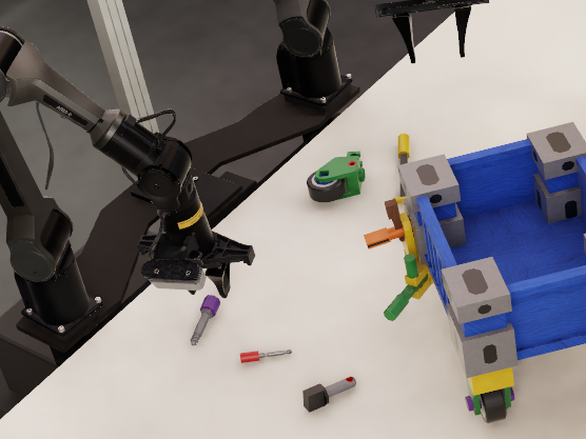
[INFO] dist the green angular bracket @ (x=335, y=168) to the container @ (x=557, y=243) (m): 0.44
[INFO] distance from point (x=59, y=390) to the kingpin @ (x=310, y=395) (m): 0.36
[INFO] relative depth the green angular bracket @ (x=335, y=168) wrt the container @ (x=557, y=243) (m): 0.34
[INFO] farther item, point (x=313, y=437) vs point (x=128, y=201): point (x=128, y=201)
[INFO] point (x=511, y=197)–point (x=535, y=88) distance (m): 0.48
